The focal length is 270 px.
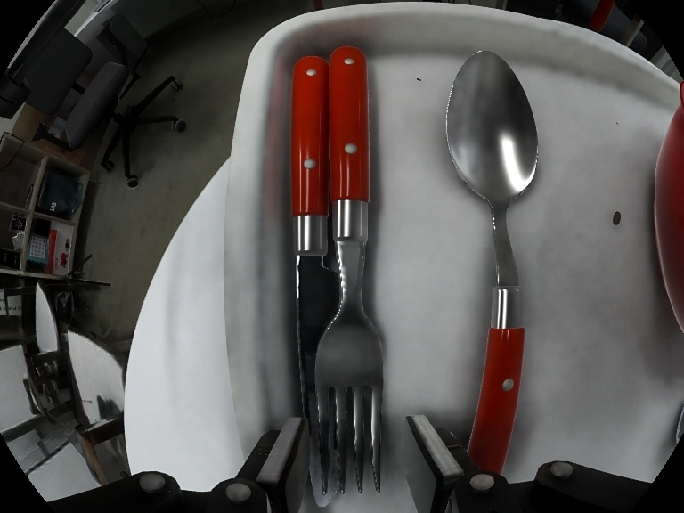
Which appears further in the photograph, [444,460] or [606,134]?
[606,134]

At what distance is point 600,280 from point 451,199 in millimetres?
82

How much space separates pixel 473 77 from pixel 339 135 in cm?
6.1

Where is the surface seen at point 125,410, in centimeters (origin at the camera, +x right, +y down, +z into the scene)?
(-14.8, 10.5, 11.6)

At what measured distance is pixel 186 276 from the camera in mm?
117

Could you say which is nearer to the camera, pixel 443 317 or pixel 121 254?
pixel 443 317

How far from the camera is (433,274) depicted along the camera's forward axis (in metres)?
0.092

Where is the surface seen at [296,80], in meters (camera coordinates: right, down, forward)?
(-0.021, -0.080, 0.101)

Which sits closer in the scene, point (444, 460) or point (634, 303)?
point (444, 460)

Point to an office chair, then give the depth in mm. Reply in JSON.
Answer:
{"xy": [102, 85], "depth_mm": 667}

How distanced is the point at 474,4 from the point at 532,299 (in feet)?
6.063

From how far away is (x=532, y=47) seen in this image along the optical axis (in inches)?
3.38

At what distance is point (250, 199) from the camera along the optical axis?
0.080 meters

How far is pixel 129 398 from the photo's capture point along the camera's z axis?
4.56 inches

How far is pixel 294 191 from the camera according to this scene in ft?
0.310

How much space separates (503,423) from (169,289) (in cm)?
16.1

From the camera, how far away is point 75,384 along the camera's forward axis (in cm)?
54.1

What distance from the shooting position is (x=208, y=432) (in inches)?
4.09

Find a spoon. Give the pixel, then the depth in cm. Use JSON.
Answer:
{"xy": [499, 146], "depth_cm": 8.9}
